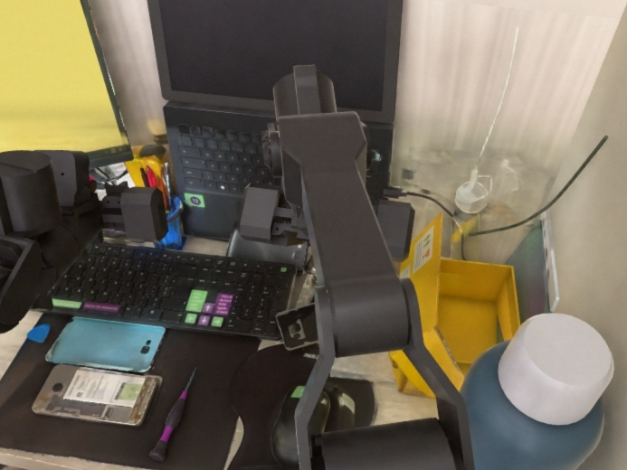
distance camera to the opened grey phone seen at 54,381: 71 cm
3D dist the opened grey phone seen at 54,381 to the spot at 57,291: 15 cm
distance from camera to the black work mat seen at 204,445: 65 cm
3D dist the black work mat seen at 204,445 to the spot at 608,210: 53 cm
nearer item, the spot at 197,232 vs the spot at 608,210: The spot at 608,210
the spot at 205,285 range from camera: 80 cm
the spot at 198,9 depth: 66 cm
